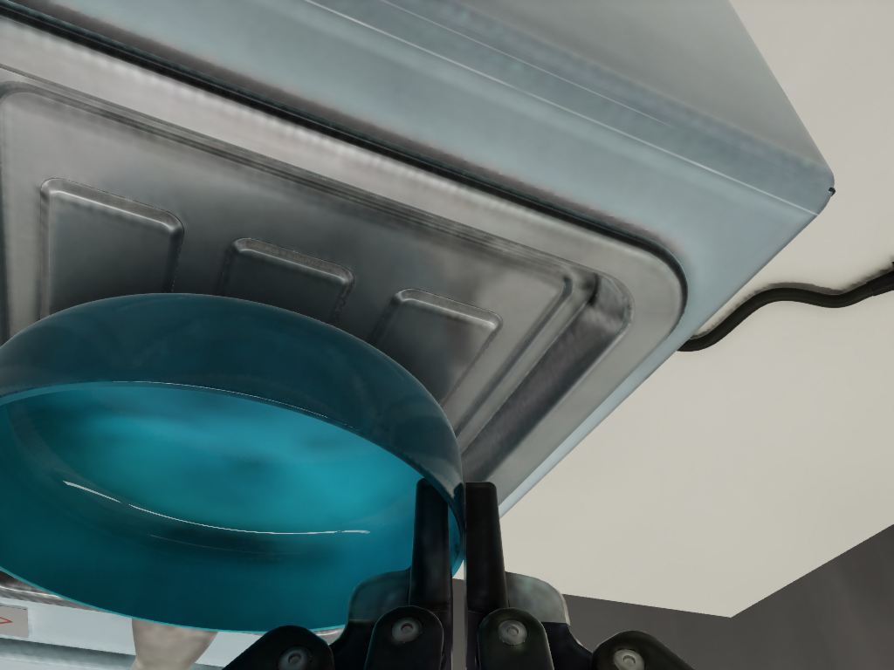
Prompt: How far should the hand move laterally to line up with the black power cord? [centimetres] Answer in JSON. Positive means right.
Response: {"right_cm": 24.7}

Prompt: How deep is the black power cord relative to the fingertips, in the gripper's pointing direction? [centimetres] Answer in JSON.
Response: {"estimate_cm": 24.8}

